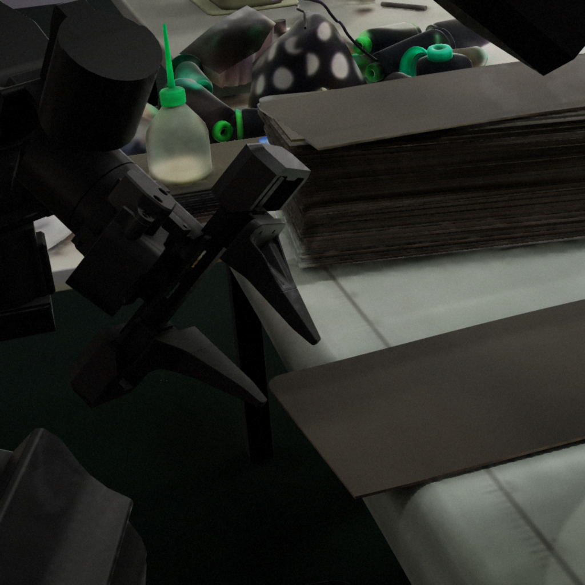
1. distance from camera to the spot at (x=305, y=551) (cm)?
About 158.9 centimeters from the camera.
2. the clear bottle at (x=181, y=155) further from lens than the spot at (x=72, y=353)
Nope.
3. Need depth of the spot at (x=220, y=505) from the camera. In cm, please.
The camera is 170.9 centimeters from the spot at (x=220, y=505).
4. Depth check: which is nearer the camera, the spot at (x=547, y=309) or the spot at (x=38, y=575)?
The spot at (x=38, y=575), by the look of it.
5. Has the spot at (x=238, y=140) got more than 60 centimeters of space between it and the camera?
Yep.
6. what is distance of the spot at (x=483, y=67) to the camera
In cm, please.
It's about 87.5 centimeters away.
7. distance from the spot at (x=547, y=309) to the clear bottle at (x=181, y=155) (cm)?
roughly 45.1 centimeters
8. Distance, the spot at (x=220, y=505) to the spot at (x=72, y=353) (cm)?
roughly 68.4 centimeters
